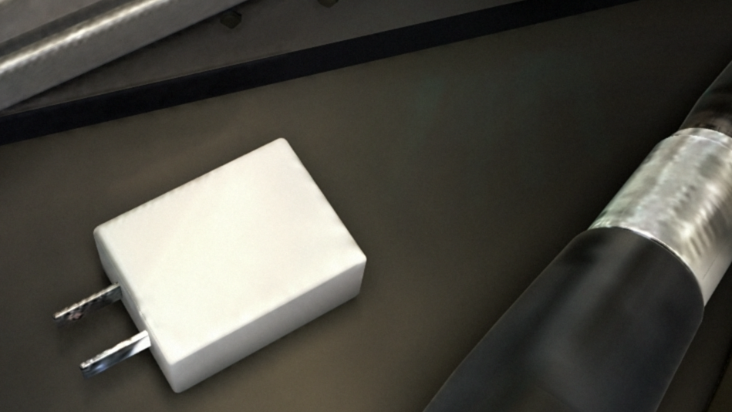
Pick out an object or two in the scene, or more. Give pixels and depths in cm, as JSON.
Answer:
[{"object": "black cylinder", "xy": [626, 332], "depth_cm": 21.8}, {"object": "white charger", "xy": [206, 305], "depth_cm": 22.9}]

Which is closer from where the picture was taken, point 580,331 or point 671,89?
point 580,331

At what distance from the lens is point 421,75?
28.6 cm

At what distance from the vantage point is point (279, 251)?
0.236 meters

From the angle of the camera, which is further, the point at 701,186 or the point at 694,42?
the point at 694,42

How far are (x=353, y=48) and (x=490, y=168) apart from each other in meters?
0.046

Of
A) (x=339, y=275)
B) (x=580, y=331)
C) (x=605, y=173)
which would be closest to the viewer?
(x=580, y=331)

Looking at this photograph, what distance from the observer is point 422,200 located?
26.9 cm

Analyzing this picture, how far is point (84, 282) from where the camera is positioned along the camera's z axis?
0.824ft

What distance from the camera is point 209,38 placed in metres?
0.270

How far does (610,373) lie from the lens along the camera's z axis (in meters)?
0.213

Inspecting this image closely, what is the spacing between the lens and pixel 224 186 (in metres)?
0.242

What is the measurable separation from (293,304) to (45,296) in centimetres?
5.9

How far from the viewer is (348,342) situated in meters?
0.250

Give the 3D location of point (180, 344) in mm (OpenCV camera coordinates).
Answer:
(-38, 28, 224)

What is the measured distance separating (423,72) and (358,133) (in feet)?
0.084

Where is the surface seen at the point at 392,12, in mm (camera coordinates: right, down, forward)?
(7, -49, 279)

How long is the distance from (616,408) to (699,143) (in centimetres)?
7.2
